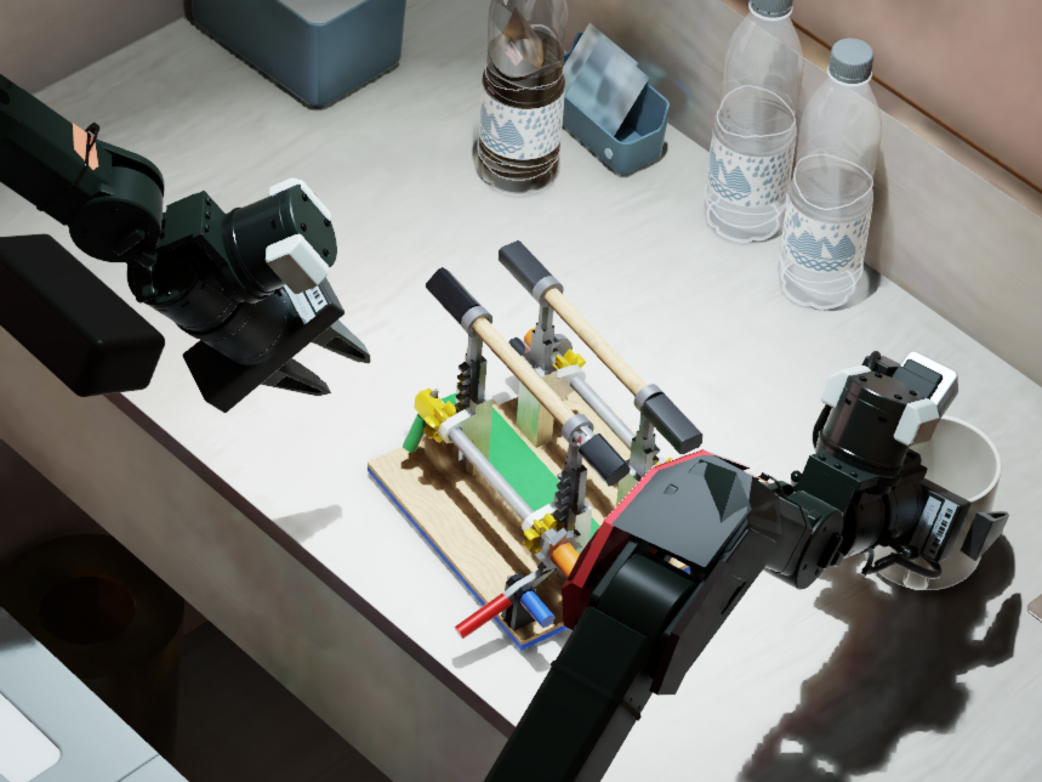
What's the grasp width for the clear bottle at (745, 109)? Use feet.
0.2
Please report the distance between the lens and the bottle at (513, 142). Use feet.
9.1
